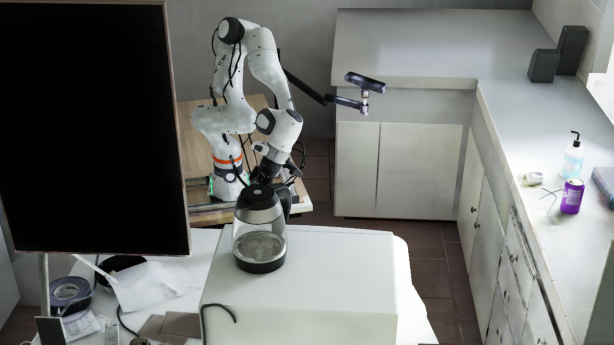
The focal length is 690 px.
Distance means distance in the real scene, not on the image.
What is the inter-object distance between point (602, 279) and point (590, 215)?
0.73 m

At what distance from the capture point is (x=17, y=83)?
1.50 m

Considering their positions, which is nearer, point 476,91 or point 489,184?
point 489,184

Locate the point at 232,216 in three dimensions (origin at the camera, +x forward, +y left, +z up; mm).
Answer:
(2727, 297, -175)

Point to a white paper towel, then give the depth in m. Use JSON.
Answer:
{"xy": [131, 288], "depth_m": 2.283}

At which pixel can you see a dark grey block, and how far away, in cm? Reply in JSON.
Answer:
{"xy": [577, 41], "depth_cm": 333.3}

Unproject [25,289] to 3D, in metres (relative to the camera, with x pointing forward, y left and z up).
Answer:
(3.334, 1.371, -0.568)

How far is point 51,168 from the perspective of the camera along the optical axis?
1608mm

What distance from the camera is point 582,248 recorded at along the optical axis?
2.21 m

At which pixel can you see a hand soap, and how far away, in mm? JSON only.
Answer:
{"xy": [576, 159], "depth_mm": 2535}

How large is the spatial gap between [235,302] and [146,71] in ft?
2.25

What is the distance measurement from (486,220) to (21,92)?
2.17 m

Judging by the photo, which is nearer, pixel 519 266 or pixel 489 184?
pixel 519 266

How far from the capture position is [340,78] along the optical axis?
349.8cm

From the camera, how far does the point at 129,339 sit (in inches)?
84.35

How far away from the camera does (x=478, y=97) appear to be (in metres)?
3.34

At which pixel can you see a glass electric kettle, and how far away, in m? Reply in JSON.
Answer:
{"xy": [254, 251], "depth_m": 1.880}

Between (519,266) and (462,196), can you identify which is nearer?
(519,266)

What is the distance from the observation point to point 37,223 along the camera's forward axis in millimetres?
1691

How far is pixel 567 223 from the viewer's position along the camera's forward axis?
233.1 centimetres

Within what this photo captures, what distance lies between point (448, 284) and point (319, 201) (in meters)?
1.02
